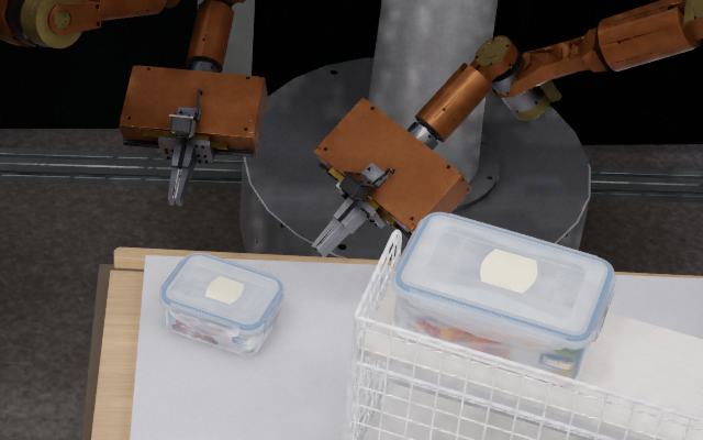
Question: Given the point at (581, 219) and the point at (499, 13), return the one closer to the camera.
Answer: the point at (581, 219)

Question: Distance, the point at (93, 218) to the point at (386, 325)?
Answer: ~1.45 m

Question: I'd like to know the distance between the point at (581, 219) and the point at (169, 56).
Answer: ~0.89 m

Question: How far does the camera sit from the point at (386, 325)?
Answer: ~1.51 m

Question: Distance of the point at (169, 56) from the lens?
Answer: ~2.97 m

